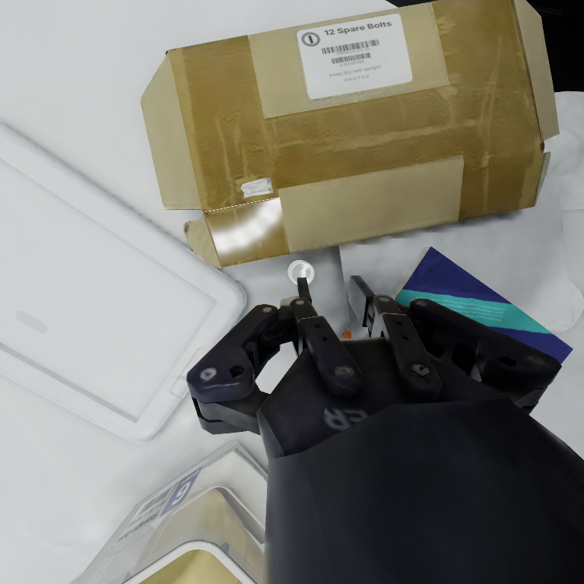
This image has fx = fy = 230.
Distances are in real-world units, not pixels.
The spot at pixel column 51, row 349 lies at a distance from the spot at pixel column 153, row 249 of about 149 millimetres.
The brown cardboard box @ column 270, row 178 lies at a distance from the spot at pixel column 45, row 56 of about 238 millimetres.
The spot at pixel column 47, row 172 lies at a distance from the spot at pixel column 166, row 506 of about 324 millimetres.
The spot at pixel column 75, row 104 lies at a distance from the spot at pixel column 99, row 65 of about 40 millimetres.
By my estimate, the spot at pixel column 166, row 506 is 215 millimetres from the camera.
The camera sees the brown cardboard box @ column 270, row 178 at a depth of 163 millimetres.
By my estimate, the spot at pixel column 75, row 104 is 205 millimetres from the camera.
